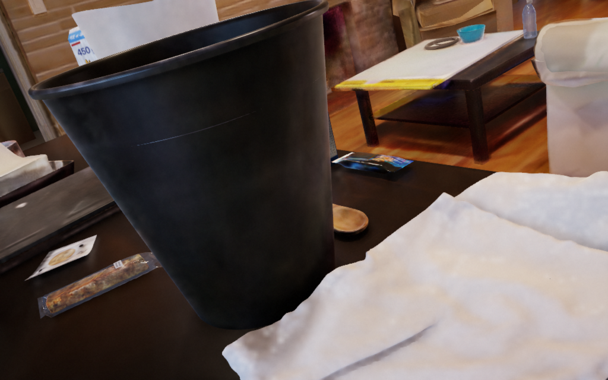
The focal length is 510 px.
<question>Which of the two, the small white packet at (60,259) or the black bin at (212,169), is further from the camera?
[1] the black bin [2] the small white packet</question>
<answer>[2]</answer>
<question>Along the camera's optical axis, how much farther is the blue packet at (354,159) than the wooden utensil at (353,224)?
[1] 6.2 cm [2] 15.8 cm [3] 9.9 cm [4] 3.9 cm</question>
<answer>[2]</answer>
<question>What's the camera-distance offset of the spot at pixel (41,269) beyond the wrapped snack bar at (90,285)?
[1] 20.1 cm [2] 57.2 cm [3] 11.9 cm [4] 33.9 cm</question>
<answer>[3]</answer>
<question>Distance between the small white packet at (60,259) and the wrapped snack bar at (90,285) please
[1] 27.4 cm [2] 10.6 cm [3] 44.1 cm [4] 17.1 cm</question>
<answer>[4]</answer>
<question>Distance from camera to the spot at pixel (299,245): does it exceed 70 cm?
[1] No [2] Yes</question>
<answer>[1]</answer>
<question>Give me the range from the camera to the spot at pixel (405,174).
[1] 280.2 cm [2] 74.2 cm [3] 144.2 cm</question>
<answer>[2]</answer>
